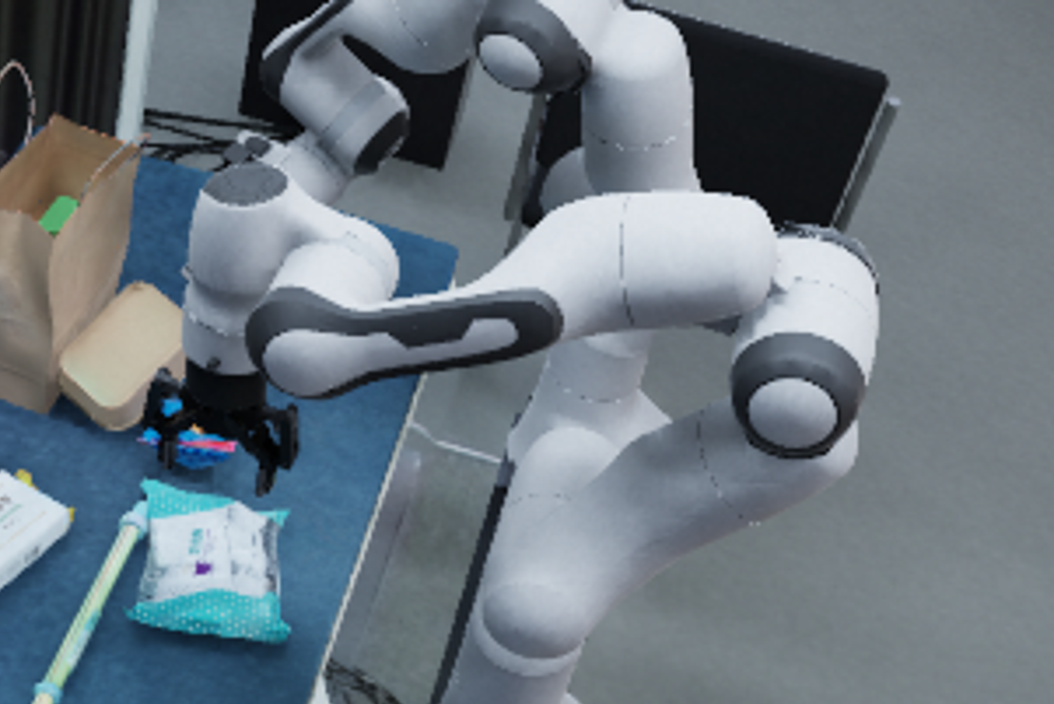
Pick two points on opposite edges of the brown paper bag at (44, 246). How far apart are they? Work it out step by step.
Physical span ≈ 33.1 cm
Endpoints: (10, 402), (72, 122)
Apparent span = √((72 − 10)² + (402 − 122)²) = 287 px
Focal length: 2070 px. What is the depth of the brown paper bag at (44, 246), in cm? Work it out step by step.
Distance from the camera = focal length × physical span ÷ apparent span = 2070 × 33.1 ÷ 287 = 238.7 cm
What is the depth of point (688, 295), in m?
1.617
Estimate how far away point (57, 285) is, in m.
2.301
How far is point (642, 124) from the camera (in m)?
2.034
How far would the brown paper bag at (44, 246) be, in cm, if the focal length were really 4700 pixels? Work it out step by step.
Distance from the camera = focal length × physical span ÷ apparent span = 4700 × 33.1 ÷ 287 = 542.1 cm
